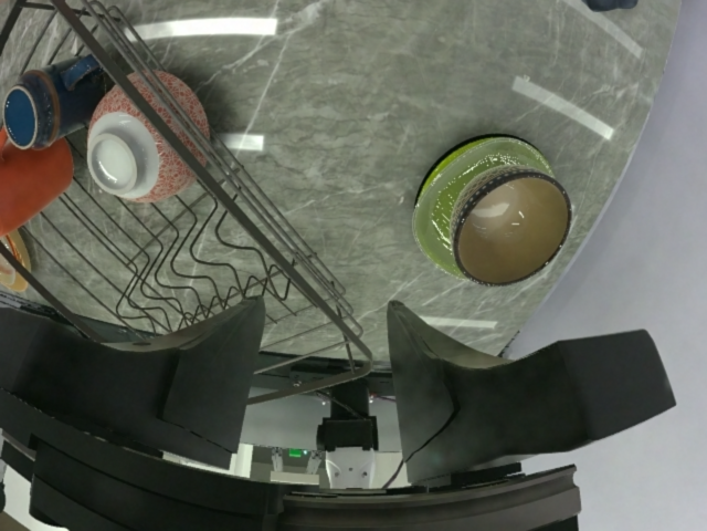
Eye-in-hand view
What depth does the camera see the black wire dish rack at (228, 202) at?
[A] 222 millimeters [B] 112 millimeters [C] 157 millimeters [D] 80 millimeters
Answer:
C
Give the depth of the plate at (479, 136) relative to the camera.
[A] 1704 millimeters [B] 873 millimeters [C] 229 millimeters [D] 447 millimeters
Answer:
C
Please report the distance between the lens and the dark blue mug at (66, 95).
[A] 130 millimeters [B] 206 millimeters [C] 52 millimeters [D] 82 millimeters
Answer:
A
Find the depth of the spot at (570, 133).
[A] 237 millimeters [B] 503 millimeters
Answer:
A
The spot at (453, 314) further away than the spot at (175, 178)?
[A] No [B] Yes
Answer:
B
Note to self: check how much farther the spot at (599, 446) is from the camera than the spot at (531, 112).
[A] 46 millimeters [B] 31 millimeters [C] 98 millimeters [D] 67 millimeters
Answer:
A
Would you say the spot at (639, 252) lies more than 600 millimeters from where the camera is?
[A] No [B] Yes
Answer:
A
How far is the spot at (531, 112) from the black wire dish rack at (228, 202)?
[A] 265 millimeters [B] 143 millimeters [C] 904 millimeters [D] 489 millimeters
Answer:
A
